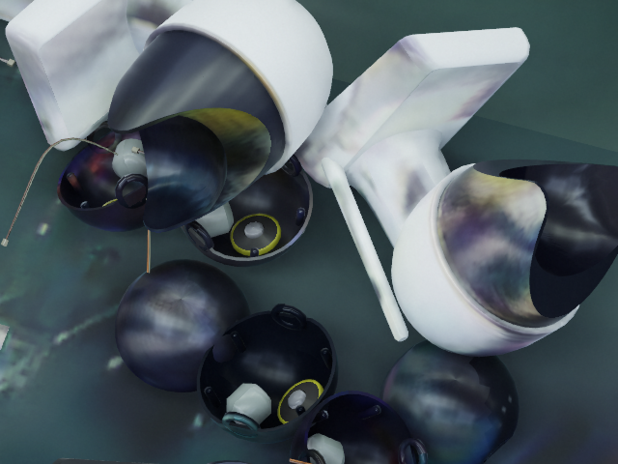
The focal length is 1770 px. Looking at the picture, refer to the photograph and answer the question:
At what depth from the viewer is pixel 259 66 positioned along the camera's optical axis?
1.060 meters

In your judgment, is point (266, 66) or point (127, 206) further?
point (127, 206)

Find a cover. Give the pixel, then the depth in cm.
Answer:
[284, 363], 113.8 cm

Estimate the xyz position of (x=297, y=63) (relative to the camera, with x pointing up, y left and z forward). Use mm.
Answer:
(102, 7, 1077)

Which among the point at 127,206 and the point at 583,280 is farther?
the point at 127,206

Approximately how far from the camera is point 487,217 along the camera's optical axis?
1.029 metres

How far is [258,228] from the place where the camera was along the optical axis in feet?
3.851

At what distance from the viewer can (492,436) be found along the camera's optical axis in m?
1.104

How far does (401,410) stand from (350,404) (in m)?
0.033

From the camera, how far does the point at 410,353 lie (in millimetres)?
1125

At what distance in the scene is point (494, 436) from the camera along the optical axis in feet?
3.624

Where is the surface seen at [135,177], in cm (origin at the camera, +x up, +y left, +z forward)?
(3.5, 11.0, 112.5)

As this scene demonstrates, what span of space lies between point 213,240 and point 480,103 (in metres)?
0.198

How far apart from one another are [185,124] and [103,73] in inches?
3.78

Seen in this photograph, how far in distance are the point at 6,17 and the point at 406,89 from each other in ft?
1.104

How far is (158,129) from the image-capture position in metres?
1.113

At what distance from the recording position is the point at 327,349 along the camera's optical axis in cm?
109.4

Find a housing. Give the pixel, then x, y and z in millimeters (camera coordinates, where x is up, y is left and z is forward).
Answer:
(479, 296), at (-38, -101, 1048)
